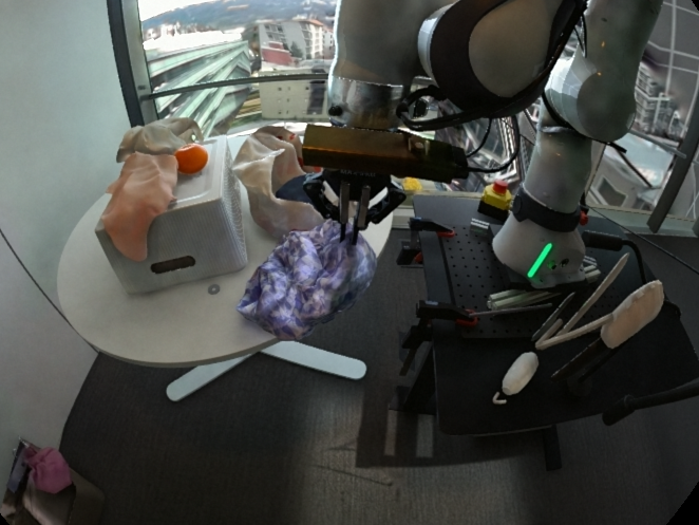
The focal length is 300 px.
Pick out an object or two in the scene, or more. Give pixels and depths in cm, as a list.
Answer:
- purple patterned clothing (297, 304): 45.2 cm
- pink cloth (123, 218): 39.9 cm
- stop switch (490, 200): 68.2 cm
- orange fruit (192, 156): 49.8 cm

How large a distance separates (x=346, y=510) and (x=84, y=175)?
1743 mm

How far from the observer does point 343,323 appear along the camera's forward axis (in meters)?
1.34

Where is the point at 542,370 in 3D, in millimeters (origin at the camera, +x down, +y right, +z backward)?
(184, 323, -404)

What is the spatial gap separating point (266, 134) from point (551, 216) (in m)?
0.68

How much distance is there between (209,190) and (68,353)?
1.25m

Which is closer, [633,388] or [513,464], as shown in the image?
[633,388]

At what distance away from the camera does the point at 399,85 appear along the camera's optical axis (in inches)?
9.64

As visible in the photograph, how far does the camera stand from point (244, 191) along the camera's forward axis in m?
0.77

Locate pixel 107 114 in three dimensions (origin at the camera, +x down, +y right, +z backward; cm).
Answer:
(-71.4, -119.4, -98.2)

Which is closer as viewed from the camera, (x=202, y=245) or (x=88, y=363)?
(x=202, y=245)

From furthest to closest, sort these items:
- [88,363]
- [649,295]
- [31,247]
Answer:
[88,363]
[31,247]
[649,295]

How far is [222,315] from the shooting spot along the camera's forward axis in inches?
18.90

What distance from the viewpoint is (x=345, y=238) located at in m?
0.41

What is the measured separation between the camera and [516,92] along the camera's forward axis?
6.30 inches

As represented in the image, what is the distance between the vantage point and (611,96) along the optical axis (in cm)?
21.0

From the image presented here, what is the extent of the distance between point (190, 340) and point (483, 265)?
0.57 metres

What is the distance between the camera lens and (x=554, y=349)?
1.412 ft
